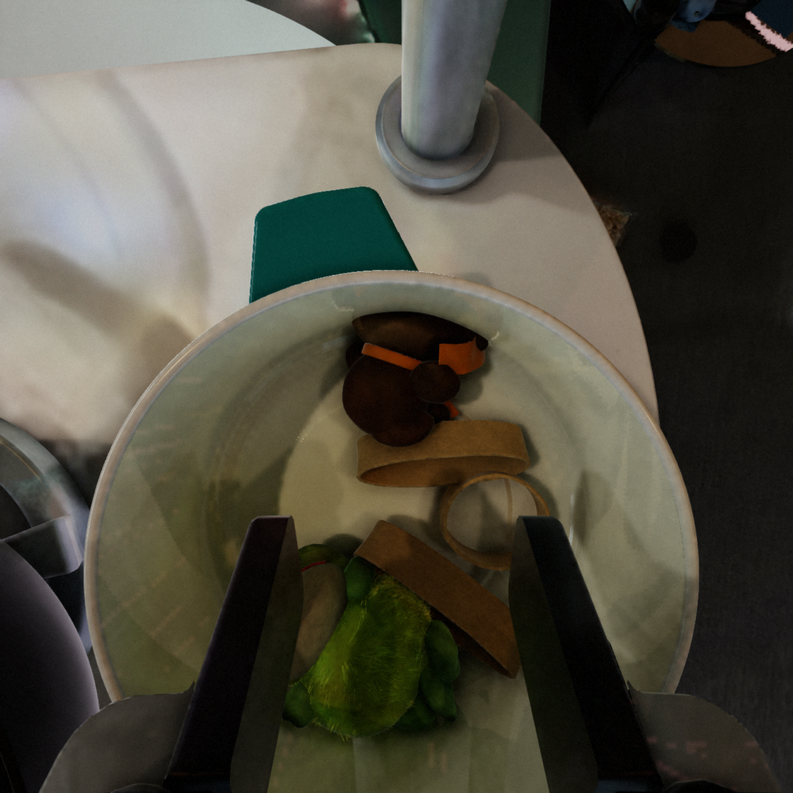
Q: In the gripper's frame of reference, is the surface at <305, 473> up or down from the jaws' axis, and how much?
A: Down by 36 mm.
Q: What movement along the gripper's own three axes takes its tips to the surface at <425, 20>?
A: Right by 5 mm / up by 79 mm / forward by 81 mm.
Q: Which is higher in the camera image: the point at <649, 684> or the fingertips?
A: The fingertips.
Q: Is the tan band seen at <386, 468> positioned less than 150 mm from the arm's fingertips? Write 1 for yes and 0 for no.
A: 1
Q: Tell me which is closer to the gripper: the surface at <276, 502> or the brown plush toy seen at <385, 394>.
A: The brown plush toy seen at <385, 394>.
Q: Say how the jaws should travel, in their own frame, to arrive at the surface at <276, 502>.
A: Left by 39 mm / down by 44 mm / forward by 60 mm.
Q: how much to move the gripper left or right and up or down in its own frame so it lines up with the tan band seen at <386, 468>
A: Left by 4 mm / down by 31 mm.
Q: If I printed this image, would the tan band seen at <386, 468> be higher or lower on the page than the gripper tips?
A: Higher.
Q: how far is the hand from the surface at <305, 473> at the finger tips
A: 80 mm.
